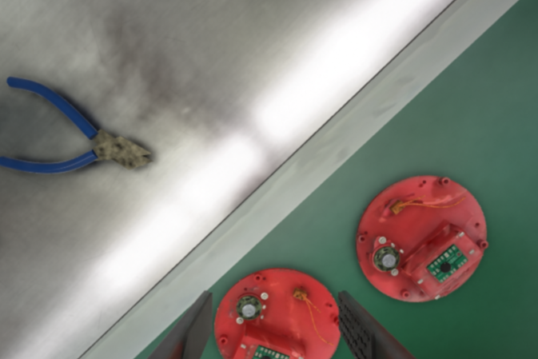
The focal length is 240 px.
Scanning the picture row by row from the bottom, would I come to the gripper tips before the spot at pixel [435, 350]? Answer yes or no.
No.

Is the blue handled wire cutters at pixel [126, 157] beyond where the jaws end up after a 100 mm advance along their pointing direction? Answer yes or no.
No.

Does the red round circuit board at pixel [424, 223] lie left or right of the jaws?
Right.

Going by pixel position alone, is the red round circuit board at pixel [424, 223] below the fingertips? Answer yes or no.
No.

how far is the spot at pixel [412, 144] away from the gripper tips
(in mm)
191 mm.

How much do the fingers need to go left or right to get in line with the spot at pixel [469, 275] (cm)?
Right 19.5 cm.

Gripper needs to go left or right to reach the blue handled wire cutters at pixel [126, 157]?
Left.

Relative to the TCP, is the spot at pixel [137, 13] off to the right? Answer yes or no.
No.

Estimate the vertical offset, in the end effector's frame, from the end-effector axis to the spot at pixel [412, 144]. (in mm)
Up 126 mm.

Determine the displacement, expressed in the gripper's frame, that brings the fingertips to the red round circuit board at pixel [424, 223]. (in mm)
Right 146 mm; up 51 mm; forward 66 mm.

